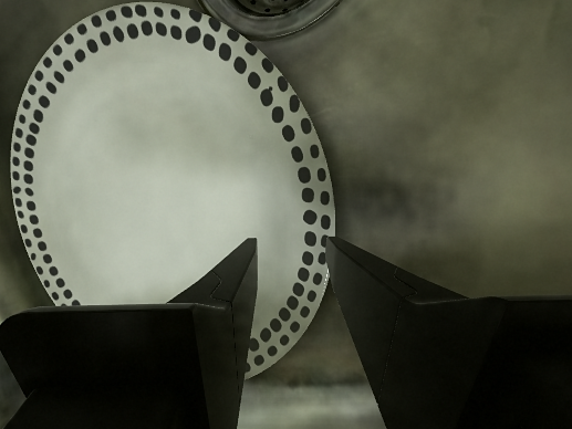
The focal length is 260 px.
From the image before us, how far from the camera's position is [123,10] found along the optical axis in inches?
5.74

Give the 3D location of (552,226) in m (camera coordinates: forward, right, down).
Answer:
(0.138, 0.127, 0.006)

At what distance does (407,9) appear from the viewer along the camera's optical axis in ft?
0.446

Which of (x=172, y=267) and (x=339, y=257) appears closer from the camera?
(x=339, y=257)

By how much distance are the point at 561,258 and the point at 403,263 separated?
0.069 m

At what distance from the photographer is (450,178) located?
144mm

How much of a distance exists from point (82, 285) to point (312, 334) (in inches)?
7.76

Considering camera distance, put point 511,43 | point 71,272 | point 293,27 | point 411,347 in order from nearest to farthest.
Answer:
point 411,347
point 511,43
point 293,27
point 71,272

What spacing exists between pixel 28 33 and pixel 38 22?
0.55 inches

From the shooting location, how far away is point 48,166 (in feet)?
0.641

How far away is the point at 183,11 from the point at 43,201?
188 mm

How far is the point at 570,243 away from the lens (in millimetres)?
137

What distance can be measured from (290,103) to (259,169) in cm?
4.3

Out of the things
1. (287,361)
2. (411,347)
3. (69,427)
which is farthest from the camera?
(287,361)

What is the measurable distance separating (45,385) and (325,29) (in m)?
0.178

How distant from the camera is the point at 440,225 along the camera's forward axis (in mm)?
149

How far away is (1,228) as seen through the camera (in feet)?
0.774

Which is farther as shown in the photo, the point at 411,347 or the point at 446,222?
the point at 446,222

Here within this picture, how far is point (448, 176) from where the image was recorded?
0.474 ft

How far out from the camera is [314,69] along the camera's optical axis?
0.494ft

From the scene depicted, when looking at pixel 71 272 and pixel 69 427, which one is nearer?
pixel 69 427

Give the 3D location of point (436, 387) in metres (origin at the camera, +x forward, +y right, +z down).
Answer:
(0.054, 0.029, 0.034)

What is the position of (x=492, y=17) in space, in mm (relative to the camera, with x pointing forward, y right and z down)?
(129, 94, -91)
